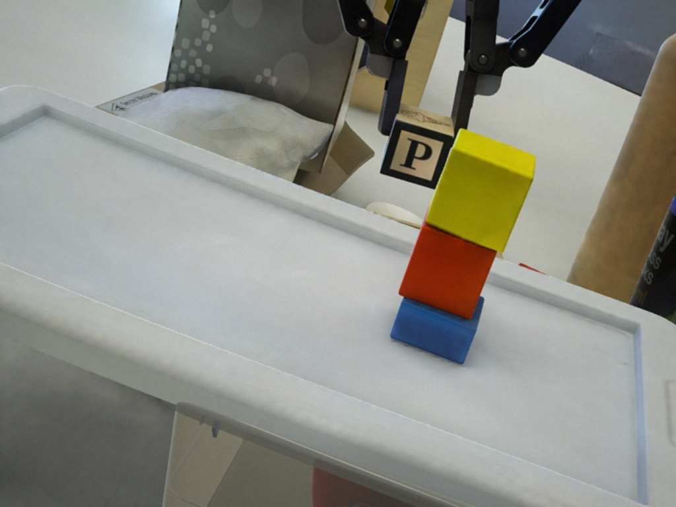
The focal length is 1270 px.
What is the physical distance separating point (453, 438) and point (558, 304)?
0.17 metres

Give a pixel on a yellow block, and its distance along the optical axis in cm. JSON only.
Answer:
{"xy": [482, 205], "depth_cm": 45.9}

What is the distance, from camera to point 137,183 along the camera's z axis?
0.55m

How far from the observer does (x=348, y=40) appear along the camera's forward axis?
783 mm

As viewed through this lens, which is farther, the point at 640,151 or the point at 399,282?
the point at 640,151

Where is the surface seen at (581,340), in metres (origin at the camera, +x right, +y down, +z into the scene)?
(0.103, 0.037, 0.537)

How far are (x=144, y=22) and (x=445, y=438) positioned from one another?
2.875 ft

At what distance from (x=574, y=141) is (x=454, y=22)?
16.21 inches

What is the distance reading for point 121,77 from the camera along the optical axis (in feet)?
3.42

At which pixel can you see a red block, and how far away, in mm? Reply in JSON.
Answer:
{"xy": [458, 277], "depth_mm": 471}

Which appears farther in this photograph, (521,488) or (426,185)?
(426,185)

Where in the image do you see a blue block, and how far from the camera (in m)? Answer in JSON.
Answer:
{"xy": [424, 333], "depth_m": 0.478}

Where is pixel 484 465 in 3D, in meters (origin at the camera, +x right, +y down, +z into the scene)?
(0.046, 0.067, 0.404)

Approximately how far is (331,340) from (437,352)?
0.139 ft

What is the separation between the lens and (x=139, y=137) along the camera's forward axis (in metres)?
0.58

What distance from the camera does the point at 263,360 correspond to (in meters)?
0.44

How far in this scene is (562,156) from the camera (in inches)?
48.20

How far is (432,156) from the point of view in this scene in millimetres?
612

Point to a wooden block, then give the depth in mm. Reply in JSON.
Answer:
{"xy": [430, 147], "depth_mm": 611}

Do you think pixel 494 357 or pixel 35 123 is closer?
pixel 494 357

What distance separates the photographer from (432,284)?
474mm
